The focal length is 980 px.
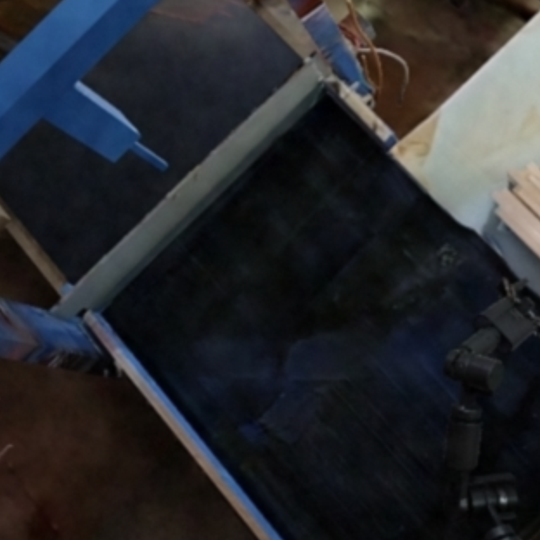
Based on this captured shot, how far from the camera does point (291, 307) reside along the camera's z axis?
2.371 metres

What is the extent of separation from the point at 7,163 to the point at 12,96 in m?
1.043

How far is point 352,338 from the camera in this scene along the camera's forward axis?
2.305 meters

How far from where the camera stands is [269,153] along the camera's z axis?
8.106ft

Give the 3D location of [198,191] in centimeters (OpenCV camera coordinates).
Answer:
(-17.0, -18.8, 238.3)

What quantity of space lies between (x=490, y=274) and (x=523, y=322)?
11.00 inches

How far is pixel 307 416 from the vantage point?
7.559ft

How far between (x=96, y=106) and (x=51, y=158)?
0.830 metres

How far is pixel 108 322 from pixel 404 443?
821mm

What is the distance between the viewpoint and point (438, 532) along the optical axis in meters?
2.151

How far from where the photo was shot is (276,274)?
2401 millimetres

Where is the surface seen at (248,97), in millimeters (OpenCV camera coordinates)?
(-52, -438, 2520)

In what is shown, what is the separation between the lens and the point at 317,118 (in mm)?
2446

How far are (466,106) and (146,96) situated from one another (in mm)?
851

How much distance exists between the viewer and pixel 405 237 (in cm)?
231.0

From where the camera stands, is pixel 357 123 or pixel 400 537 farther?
pixel 357 123

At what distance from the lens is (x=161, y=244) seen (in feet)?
8.083

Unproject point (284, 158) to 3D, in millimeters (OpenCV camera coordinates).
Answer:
(39, -278, 2454)

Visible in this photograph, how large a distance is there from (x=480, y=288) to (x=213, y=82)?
2.904ft
